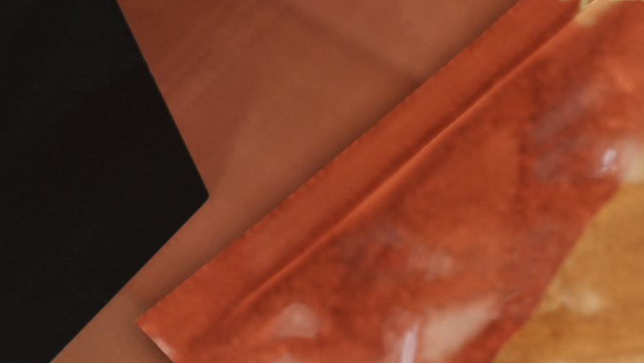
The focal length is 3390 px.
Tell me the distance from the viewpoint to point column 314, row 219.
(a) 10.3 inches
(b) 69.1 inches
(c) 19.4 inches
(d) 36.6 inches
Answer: c
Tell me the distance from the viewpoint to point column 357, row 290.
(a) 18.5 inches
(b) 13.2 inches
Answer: a
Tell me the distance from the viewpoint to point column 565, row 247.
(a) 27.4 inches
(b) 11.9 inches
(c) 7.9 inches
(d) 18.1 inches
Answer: d
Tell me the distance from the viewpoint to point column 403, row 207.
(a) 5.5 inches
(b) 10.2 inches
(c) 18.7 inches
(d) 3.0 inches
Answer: c
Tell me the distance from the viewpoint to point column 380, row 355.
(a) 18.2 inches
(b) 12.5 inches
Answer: a
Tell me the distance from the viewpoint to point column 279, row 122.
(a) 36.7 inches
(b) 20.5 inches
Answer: b
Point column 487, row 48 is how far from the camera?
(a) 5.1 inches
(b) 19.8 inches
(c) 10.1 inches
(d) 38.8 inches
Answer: b
